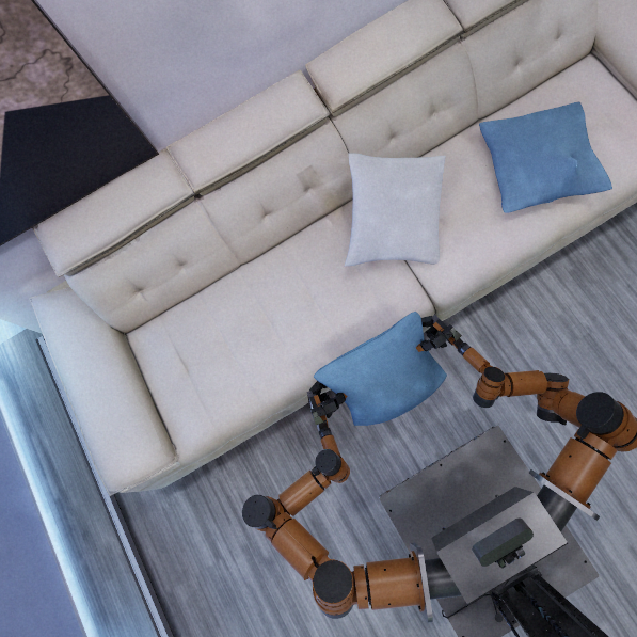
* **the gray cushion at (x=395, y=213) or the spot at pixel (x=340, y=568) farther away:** gray cushion at (x=395, y=213)
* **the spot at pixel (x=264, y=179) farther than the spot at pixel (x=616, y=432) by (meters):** 0.52
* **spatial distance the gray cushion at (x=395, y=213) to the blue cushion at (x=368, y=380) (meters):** 0.65
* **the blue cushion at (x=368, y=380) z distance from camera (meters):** 1.93
